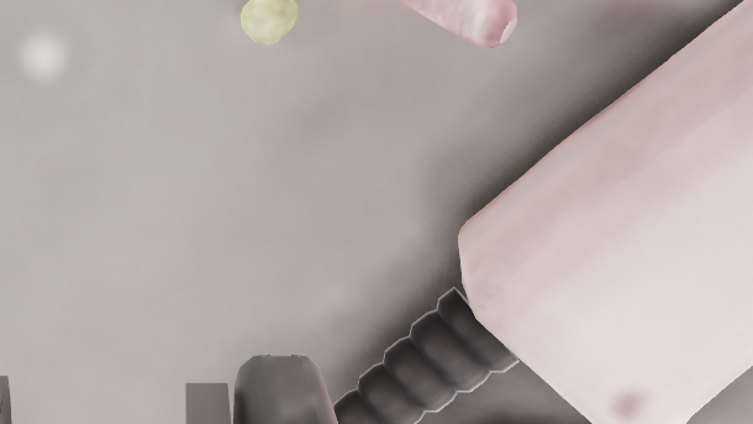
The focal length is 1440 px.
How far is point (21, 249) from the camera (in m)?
0.160
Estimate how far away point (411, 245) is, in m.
0.159
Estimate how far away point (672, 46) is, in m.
0.149
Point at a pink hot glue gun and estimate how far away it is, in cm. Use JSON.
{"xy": [586, 244], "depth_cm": 13.7}
